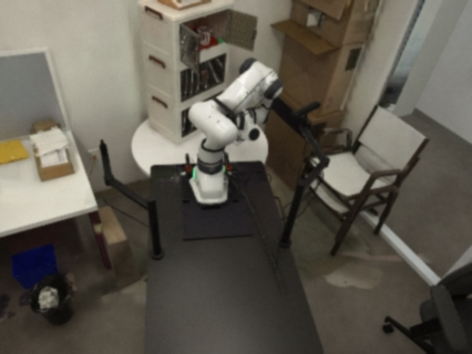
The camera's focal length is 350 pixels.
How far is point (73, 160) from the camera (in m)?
2.14
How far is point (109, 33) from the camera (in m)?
2.12
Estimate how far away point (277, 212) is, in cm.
164.2
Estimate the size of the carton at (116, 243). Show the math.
Real size ≈ 54.9 cm
Endpoints: (104, 207), (129, 283)
Size in the image = √((129 − 104)² + (283 − 207)²) = 80 px
